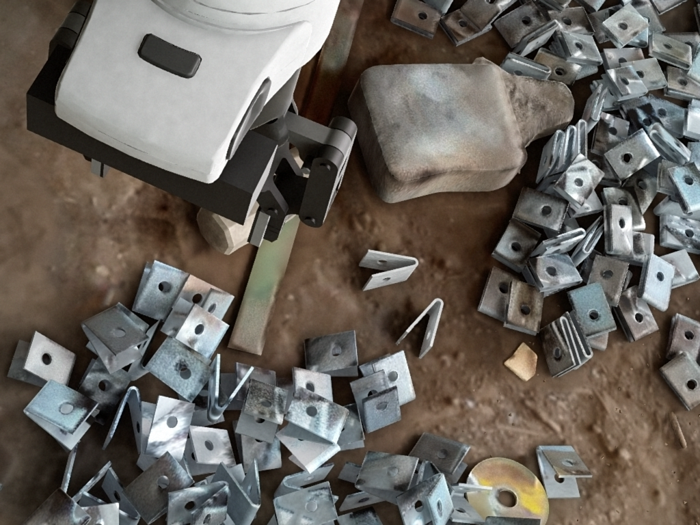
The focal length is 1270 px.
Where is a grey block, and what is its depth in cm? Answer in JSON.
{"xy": [424, 155], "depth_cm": 104.8}
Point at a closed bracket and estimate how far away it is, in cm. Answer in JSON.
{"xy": [657, 278], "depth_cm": 109.8}
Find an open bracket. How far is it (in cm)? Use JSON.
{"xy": [440, 496], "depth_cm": 90.4}
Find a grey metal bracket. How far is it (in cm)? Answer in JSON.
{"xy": [402, 268], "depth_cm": 101.8}
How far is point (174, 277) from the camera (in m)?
0.958
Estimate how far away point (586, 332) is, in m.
1.051
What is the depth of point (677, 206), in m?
1.123
